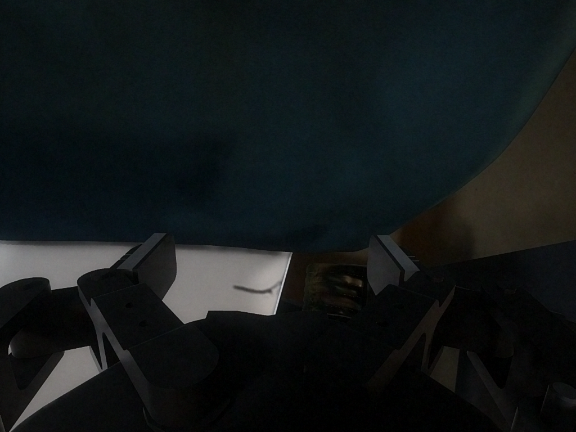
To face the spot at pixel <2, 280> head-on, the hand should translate 0.181 m left and 0.046 m down.
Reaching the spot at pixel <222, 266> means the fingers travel 0.042 m left, 0.055 m down and 0.095 m forward.
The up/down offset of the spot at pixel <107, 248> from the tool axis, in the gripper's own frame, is 0.034 m down.
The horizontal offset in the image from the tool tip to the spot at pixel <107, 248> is 0.123 m left.
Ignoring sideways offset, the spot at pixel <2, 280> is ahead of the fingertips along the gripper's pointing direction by 0.059 m.
